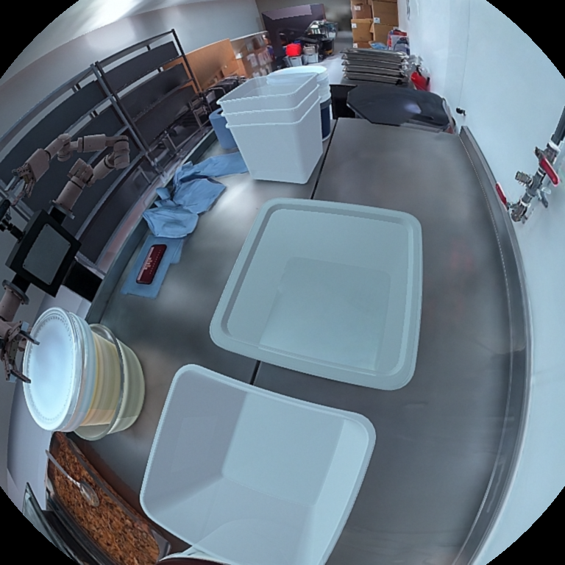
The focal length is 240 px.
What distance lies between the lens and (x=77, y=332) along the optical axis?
0.351 meters

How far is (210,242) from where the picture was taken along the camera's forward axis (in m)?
0.674

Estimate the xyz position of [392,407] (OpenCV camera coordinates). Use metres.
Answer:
(0.213, 0.243, 0.387)

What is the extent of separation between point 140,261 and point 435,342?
0.871 meters

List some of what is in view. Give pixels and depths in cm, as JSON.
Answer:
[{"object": "crumpled blue paper towel", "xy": [190, 190], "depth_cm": 79.9}, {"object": "low yogurt tub", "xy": [133, 393], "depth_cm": 44.3}, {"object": "white square tub", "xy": [207, 468], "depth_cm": 33.2}, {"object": "white round bucket lid", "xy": [53, 375], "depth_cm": 31.5}]

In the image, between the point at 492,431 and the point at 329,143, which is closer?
the point at 492,431

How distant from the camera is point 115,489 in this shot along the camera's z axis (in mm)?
364

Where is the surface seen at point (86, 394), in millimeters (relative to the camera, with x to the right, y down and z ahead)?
(-379, 217, 318)

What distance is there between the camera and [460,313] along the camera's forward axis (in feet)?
1.433

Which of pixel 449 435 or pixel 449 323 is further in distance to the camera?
pixel 449 323

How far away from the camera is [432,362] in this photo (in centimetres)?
40.8

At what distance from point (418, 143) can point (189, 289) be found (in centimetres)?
99.1

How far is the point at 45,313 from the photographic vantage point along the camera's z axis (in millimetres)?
375

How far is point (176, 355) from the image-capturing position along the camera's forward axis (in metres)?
0.528

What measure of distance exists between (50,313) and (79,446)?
1.504ft

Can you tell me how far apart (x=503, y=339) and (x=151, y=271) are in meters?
0.972

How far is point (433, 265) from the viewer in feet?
1.654
